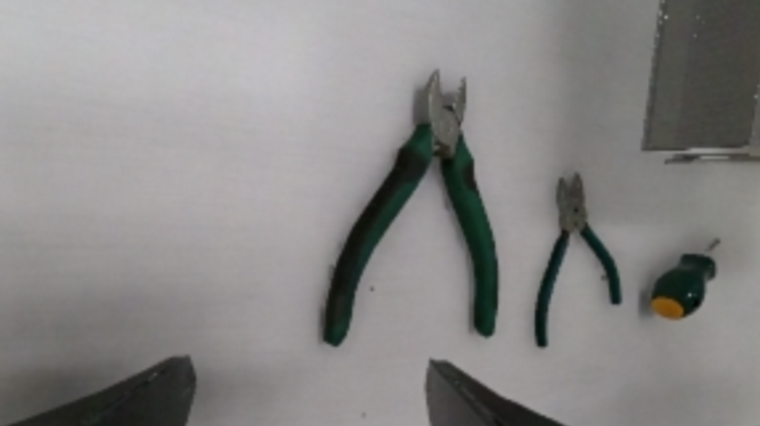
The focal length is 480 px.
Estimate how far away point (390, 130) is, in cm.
26.3
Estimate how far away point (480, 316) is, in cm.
30.6
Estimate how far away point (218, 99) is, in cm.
21.9
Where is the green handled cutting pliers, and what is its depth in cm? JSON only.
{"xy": [440, 136], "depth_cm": 26.3}
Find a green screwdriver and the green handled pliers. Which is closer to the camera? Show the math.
Green screwdriver: pixel (695, 273), depth ≈ 38.4 cm
Green handled pliers: pixel (565, 202), depth ≈ 32.7 cm
Comparison: 32.7 < 38.4
Answer: green handled pliers
